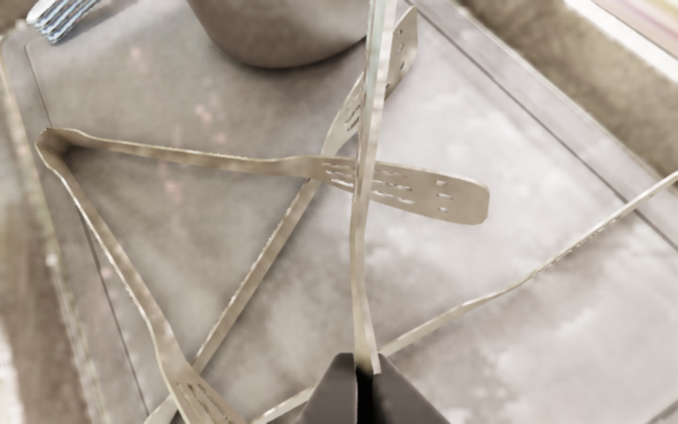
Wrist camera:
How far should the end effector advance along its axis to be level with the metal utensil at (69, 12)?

12.3 inches more.

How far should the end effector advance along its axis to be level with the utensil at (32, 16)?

12.0 inches more.

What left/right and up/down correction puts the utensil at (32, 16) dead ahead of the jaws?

Needs 10.6 inches left and 4.8 inches up to point at the utensil at (32, 16).

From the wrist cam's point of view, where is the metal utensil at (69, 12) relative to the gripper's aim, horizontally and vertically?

You'd go 9.5 inches left and 4.9 inches up.

